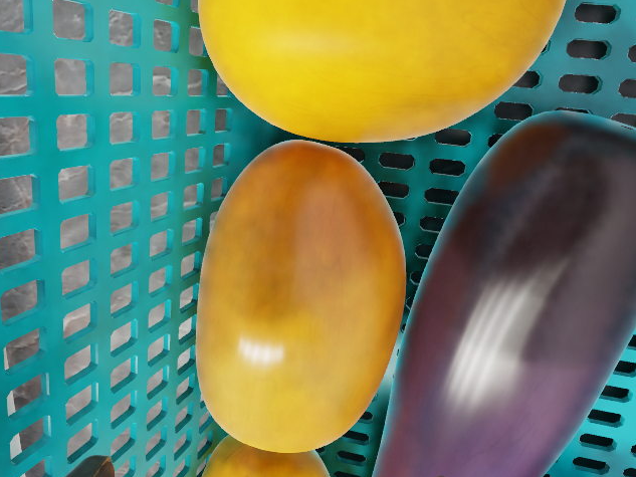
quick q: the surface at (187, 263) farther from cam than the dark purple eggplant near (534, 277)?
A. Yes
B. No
A.

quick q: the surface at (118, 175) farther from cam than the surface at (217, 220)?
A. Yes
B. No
A.

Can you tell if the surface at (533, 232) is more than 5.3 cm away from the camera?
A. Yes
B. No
A.

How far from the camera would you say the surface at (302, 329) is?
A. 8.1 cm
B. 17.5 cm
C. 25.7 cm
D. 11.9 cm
D.

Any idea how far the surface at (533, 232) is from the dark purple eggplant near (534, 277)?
1.0 cm.

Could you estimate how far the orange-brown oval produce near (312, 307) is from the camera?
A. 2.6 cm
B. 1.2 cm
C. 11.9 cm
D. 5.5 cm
C.

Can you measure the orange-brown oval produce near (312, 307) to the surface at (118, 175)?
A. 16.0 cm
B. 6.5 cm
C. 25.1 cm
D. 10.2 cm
D.

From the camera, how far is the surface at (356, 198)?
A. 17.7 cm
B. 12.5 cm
B.

